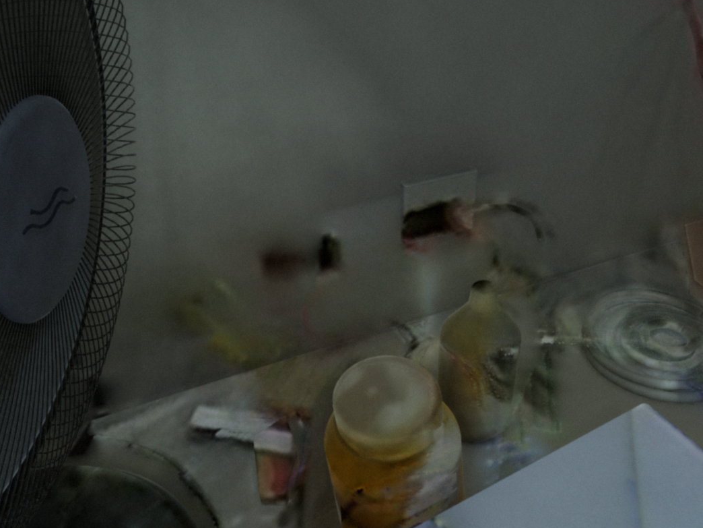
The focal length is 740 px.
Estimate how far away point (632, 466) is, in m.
0.477
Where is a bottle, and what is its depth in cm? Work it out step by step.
Position in the image: (479, 322)
Endpoints: (438, 358), (518, 362)
Size in the image = sqrt((518 - 438)**2 + (362 - 358)**2) = 80 px
Real size ~ 7.8 cm
Depth = focal length * real size / size in the image = 740 * 7.8 / 80 = 72.2 cm
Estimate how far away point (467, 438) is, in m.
0.749
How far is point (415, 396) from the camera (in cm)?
57.6
